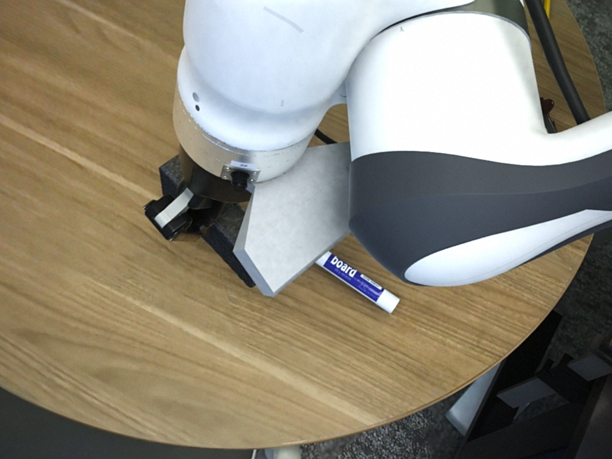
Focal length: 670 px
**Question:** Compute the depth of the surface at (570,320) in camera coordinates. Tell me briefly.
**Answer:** The depth is 1.51 metres.

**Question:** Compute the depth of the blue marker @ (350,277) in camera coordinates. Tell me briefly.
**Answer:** The depth is 0.68 metres.

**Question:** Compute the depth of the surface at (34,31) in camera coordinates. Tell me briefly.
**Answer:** The depth is 0.77 metres.

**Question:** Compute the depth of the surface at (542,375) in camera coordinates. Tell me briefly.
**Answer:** The depth is 0.72 metres.

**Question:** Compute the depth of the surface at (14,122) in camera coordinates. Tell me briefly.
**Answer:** The depth is 0.72 metres.

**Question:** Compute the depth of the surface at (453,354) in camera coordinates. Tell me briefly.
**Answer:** The depth is 0.67 metres.

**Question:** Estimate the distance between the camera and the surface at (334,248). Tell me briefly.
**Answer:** Its depth is about 0.71 metres.

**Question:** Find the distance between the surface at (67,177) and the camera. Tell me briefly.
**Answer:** Roughly 0.70 metres from the viewpoint.

